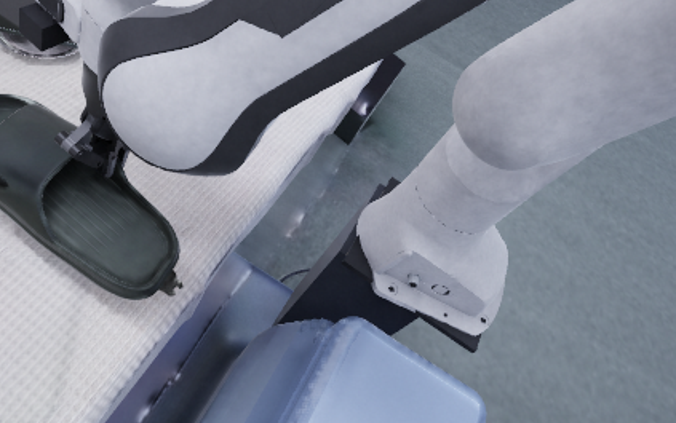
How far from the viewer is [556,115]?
368mm

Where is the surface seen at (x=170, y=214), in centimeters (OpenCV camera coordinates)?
(-20.8, 0.3, 62.4)

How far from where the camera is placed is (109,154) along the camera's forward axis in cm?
47.8

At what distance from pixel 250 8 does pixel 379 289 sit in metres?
0.51

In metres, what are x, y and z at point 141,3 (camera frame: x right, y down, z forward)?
(-0.128, -0.135, 0.316)

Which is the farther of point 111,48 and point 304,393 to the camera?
point 304,393

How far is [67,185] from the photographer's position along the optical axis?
0.51 metres

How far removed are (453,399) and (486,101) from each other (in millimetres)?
374

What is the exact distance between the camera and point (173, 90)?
0.770 ft

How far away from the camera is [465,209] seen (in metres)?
0.55

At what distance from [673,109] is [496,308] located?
404 mm

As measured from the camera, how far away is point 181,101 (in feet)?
0.78

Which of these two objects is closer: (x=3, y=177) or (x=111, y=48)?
(x=111, y=48)

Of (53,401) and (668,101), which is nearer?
(668,101)

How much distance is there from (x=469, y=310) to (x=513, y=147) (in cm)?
34.6

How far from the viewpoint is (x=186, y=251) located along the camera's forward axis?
0.61 meters

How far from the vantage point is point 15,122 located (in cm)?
48.9
